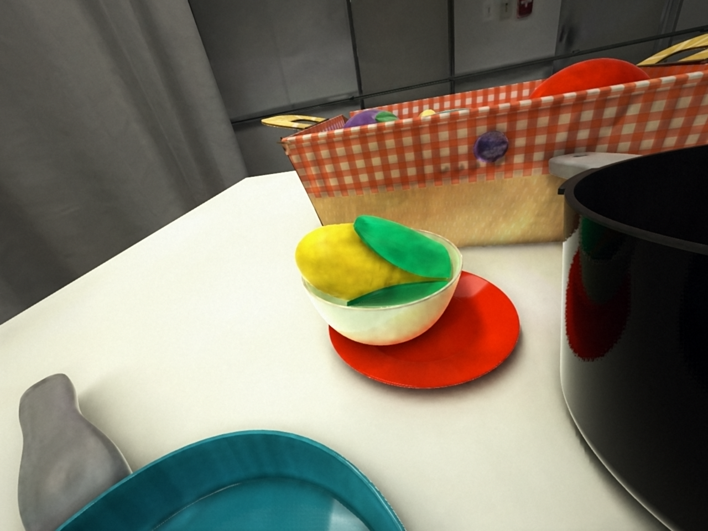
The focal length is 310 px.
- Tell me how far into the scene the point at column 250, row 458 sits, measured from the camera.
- around 0.106 m
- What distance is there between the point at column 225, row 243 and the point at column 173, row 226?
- around 0.145 m
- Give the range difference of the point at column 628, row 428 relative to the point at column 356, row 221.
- around -0.056 m
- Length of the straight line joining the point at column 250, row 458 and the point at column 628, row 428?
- around 0.110 m
